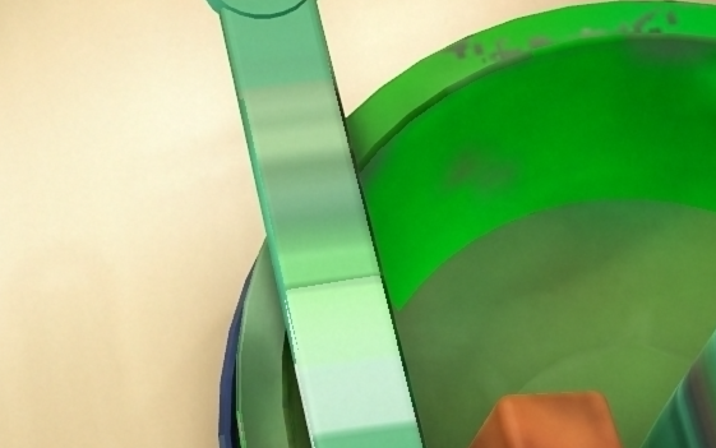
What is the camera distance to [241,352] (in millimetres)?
286

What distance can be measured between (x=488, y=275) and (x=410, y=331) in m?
0.02

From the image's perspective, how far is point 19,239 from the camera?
0.36 meters

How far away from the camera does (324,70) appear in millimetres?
304

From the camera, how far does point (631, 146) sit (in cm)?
33.7

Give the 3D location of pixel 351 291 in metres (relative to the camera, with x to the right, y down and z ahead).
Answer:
(-0.001, 0.011, 0.284)

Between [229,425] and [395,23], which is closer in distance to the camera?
[229,425]

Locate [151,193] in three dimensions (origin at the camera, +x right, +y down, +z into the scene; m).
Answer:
(-0.042, -0.006, 0.368)

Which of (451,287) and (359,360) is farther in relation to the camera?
(451,287)

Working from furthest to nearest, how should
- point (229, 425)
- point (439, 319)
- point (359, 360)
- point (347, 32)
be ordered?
point (347, 32) → point (439, 319) → point (229, 425) → point (359, 360)

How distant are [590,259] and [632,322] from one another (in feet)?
0.05

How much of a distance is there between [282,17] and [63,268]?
82 millimetres

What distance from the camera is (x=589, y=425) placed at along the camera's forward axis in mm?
278

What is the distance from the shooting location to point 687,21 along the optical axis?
31.8 centimetres

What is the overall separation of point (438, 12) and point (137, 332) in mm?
98

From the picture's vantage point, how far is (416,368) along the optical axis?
330 millimetres

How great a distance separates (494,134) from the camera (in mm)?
326
